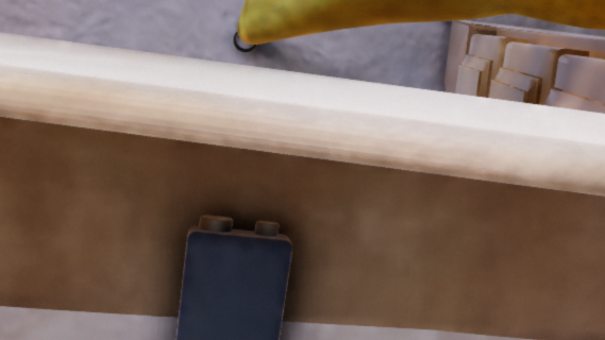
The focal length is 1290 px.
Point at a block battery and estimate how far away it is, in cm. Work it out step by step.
Location: (220, 287)
Edges: (178, 312), (281, 324)
Apparent size = √((281 − 178)² + (324 − 312)²) = 104 px
Physical size ≈ 2.5 cm
Distance from the camera = focal length × physical size ÷ apparent size = 1290 × 2.5 ÷ 104 = 31.0 cm
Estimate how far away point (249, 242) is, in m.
0.310
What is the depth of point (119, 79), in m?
0.217
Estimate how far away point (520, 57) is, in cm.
59.6
